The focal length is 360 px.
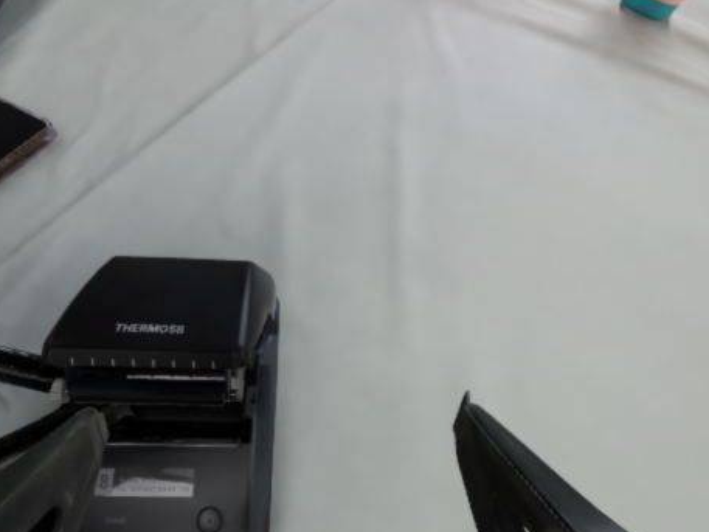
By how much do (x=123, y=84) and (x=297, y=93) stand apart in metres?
0.16

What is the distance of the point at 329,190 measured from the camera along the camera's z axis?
0.29 m

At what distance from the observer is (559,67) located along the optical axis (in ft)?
1.40

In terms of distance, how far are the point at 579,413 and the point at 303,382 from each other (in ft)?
0.55

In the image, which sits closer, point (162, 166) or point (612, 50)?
point (162, 166)

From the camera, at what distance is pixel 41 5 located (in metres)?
0.34

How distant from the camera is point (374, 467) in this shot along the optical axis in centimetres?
20.9

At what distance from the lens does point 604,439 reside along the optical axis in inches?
9.50

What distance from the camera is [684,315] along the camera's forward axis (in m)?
0.29

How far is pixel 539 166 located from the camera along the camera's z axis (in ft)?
1.13

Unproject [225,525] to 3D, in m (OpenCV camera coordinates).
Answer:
(-0.058, 0.110, 0.157)

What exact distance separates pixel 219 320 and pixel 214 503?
0.08m

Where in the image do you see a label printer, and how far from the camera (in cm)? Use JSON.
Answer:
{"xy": [213, 495], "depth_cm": 15.4}

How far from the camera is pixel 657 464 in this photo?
24.1cm

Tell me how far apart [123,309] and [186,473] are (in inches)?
3.04

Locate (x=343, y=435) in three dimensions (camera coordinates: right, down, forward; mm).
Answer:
(-10, 94, 212)

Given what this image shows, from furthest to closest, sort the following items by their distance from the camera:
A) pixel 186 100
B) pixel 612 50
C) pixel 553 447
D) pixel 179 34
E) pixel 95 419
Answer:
pixel 612 50, pixel 179 34, pixel 186 100, pixel 553 447, pixel 95 419

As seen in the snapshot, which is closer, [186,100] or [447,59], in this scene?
[186,100]
